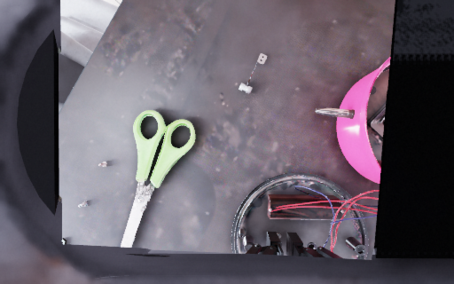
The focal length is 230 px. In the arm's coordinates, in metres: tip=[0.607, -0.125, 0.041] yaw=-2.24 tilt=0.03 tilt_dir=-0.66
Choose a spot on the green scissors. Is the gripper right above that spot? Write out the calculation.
Green scissors: at (164, 157)
Spot straight below the gripper: (278, 237)
Gap right in the image ≈ -0.103 m
Gap up in the image ≈ 0.067 m
Image right, in the arm's axes = (cos(yaw), sin(yaw)) = (cos(-2.24), sin(-2.24)) = (-0.620, -0.784)
Image up, in the arm's axes = (-sin(yaw), cos(yaw)) = (0.784, -0.620)
Move = gap right × image right + gap up × image up = -0.103 × (-0.620, -0.784) + 0.067 × (0.784, -0.620) = (0.116, 0.039) m
New position = tip + move = (0.607, -0.125) + (0.116, 0.039) = (0.723, -0.086) m
Distance to move = √(0.116² + 0.039²) = 0.122 m
Lined up (within 0.02 m)? 0.122 ≥ 0.02, so no
